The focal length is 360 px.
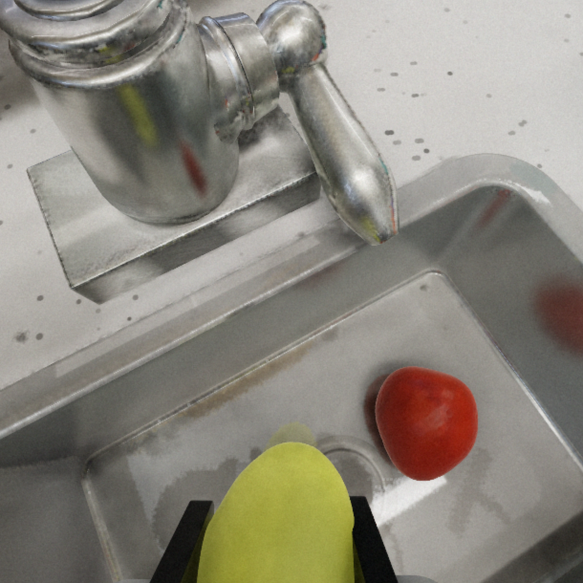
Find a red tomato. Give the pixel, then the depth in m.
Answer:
(422, 420), 0.141 m

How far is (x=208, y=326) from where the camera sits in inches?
4.84

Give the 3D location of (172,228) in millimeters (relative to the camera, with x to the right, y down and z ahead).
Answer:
(-38, -20, 116)

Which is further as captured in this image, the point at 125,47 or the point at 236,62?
the point at 236,62

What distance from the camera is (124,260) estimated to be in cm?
11.3

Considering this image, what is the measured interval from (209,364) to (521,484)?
0.500 ft

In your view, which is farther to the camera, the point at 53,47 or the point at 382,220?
the point at 382,220

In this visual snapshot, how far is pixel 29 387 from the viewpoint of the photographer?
118mm

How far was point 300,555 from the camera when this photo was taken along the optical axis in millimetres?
78

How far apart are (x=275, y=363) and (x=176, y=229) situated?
94 millimetres

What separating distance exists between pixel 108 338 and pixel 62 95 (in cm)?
7.7

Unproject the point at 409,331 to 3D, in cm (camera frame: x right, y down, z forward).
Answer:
(6.2, 2.1, 18.9)

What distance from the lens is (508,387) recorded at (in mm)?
180

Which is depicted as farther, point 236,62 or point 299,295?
point 299,295

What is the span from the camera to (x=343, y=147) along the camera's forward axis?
0.10 m

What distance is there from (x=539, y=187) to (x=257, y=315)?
0.12 m

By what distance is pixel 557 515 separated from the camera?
0.534 ft

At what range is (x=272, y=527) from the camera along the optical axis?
0.08 metres

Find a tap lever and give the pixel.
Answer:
[299, 41]
